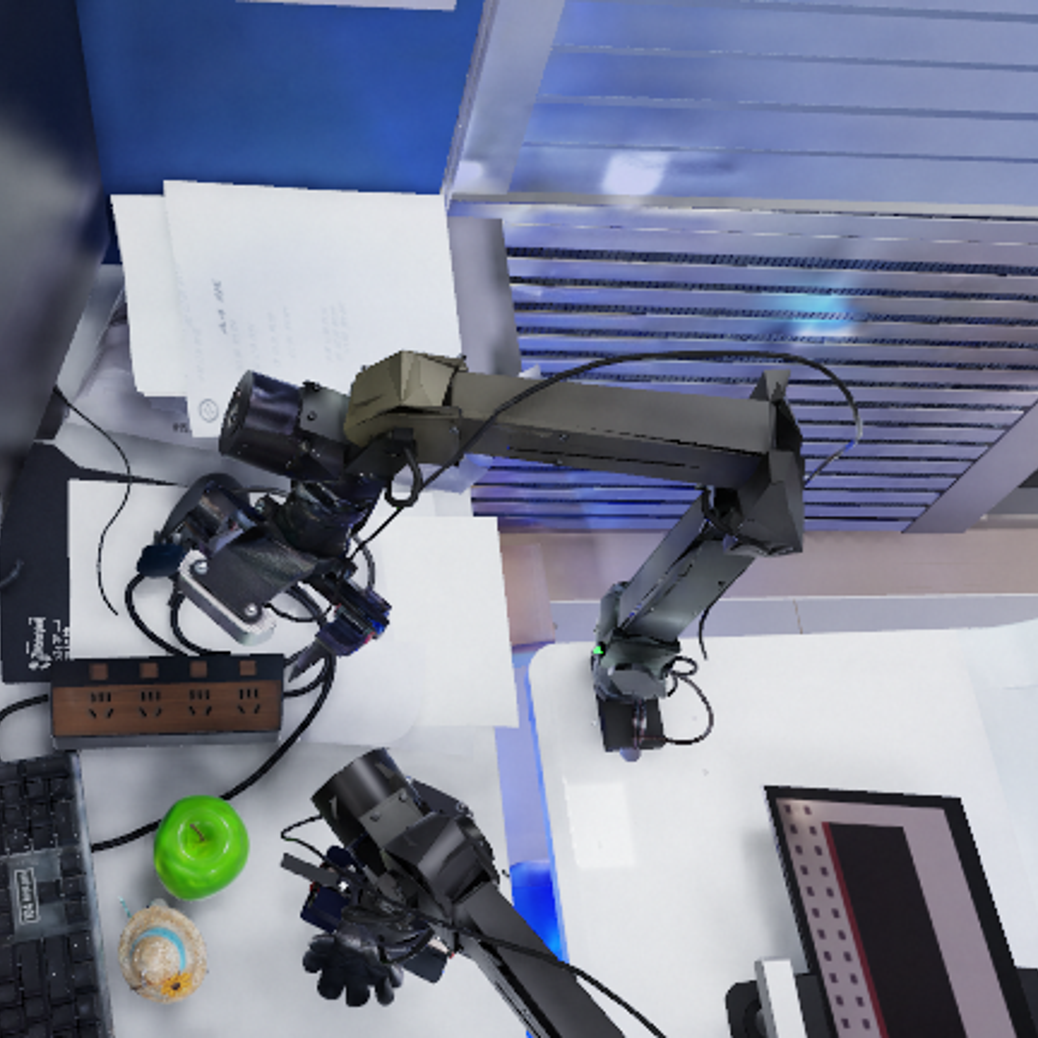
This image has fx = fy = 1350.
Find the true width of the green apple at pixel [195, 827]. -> 3.0 inches
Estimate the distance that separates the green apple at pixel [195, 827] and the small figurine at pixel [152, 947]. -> 3.7 inches
